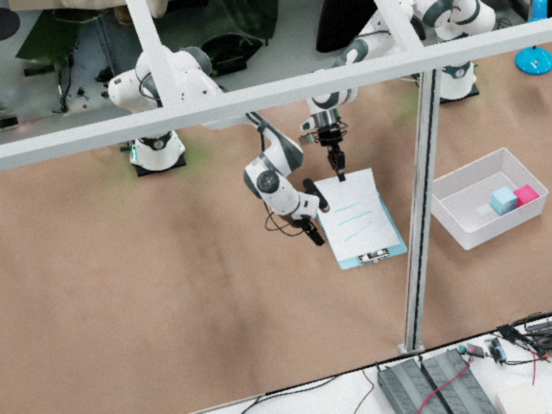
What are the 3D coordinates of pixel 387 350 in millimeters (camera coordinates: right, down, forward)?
(333, 427, 4103)

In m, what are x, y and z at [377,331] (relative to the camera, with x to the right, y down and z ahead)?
(0.305, 0.374, 4.151)

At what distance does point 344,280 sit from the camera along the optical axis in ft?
14.049

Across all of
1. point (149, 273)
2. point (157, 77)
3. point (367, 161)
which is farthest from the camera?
point (367, 161)

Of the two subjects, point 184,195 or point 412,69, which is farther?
point 184,195

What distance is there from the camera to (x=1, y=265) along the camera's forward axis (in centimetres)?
436.5

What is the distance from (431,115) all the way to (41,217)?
5.334 feet

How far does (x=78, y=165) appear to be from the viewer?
182.67 inches

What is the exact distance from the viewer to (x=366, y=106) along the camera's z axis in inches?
188.15

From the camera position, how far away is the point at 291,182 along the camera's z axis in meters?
4.558

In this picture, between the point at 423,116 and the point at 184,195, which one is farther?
the point at 184,195

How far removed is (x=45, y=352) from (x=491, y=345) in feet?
4.373

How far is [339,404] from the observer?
3.988 metres

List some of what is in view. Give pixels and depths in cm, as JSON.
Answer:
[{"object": "grey power supply", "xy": [402, 381], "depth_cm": 396.3}, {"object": "blue block", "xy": [502, 197], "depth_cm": 440.0}, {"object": "white plastic box", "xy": [466, 217], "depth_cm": 443.1}, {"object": "blue desk lamp", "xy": [535, 57], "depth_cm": 487.0}]

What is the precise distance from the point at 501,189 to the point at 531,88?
555 millimetres

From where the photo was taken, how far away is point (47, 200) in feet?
14.893

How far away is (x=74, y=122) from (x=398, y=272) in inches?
79.75

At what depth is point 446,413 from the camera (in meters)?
3.891
